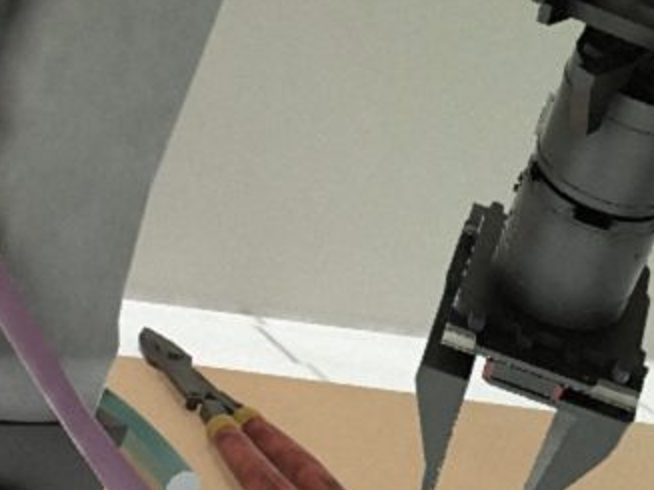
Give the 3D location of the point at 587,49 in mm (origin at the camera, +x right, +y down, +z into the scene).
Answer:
(94, -70, 577)

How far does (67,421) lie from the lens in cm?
33.5

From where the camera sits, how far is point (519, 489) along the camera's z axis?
2.948 feet

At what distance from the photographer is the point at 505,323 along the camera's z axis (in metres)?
0.617

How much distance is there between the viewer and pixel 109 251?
37.5 cm

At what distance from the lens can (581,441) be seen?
0.620m

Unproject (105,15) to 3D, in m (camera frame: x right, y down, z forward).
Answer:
(-0.047, -0.049, 0.348)

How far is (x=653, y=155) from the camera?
0.571 meters

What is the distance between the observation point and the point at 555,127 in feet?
1.935

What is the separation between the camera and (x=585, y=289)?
23.94 inches

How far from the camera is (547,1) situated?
1.886ft

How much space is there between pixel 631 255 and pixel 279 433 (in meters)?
0.267

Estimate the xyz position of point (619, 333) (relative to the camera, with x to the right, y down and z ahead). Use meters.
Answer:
(0.116, 0.035, 0.626)
